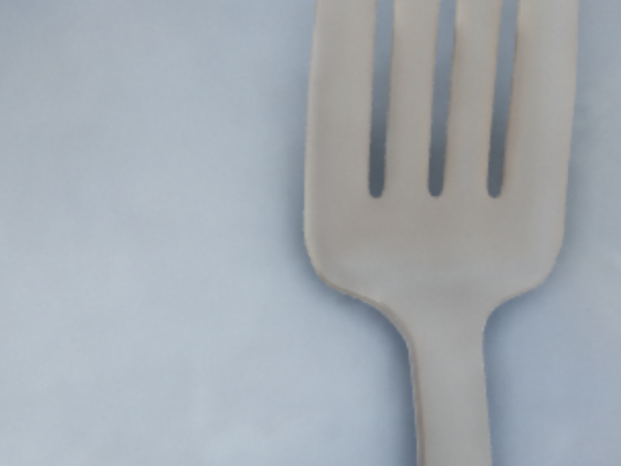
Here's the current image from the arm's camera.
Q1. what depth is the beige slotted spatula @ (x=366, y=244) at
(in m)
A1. The camera is 0.321 m from the beige slotted spatula @ (x=366, y=244).

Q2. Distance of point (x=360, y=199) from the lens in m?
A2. I'd estimate 0.317 m.

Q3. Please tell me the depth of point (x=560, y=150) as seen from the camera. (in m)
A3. I'd say 0.319 m.

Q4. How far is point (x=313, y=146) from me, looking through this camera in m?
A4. Close to 0.310 m.

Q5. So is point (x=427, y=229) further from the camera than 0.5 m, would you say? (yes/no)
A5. No

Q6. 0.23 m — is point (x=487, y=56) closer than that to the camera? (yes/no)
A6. No

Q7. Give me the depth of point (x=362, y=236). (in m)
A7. Looks like 0.320 m.

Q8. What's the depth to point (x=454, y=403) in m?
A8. It's about 0.306 m away.

